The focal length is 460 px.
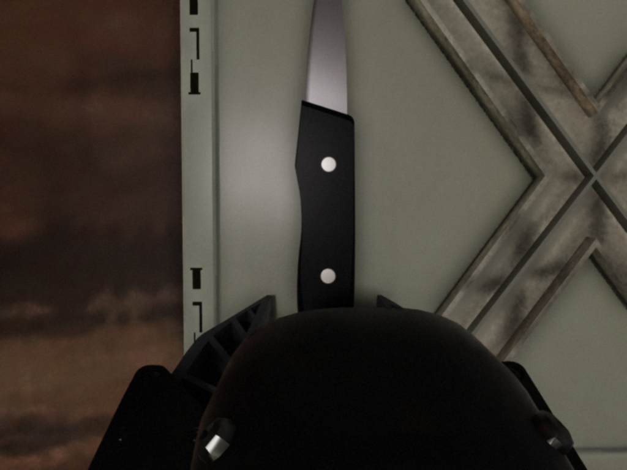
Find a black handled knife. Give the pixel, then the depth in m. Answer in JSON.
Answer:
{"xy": [323, 87], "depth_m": 0.172}

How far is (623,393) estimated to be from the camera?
0.184 metres

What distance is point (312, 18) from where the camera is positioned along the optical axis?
0.562 ft

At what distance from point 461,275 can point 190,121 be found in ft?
0.402

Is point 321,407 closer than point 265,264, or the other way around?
point 321,407

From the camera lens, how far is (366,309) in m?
0.044

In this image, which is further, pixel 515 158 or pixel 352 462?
pixel 515 158

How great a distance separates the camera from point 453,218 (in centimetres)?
18.1

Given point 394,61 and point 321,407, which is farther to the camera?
point 394,61

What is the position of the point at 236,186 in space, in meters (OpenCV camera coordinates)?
(-0.030, -0.019, 0.180)

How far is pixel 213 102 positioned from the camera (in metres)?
0.177

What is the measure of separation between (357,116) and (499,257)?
0.078 metres

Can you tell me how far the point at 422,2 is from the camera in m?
0.169

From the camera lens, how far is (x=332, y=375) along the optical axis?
0.106 feet

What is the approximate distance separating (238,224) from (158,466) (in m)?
0.105

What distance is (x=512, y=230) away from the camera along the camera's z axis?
17.8 cm

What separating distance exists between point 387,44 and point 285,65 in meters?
0.041

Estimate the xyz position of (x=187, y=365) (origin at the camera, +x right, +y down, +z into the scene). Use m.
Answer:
(-0.034, 0.035, 0.122)
